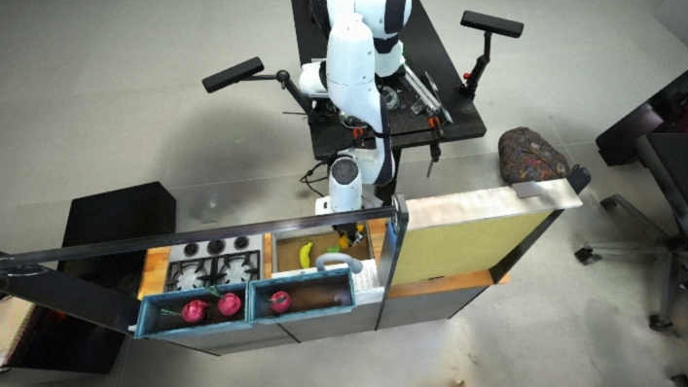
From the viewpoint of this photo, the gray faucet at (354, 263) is 840 millimeters away.
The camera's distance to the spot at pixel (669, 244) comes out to 1336 millimeters.
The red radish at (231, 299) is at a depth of 807 millimeters.
